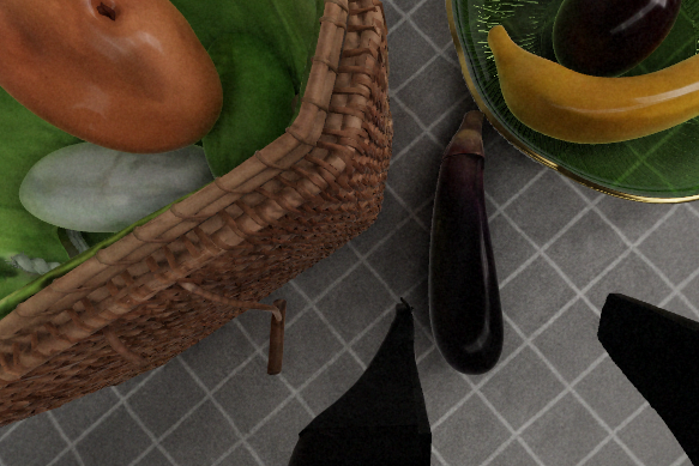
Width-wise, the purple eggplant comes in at 0.035 m.
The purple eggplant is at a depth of 0.160 m.
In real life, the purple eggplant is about 0.141 m long.
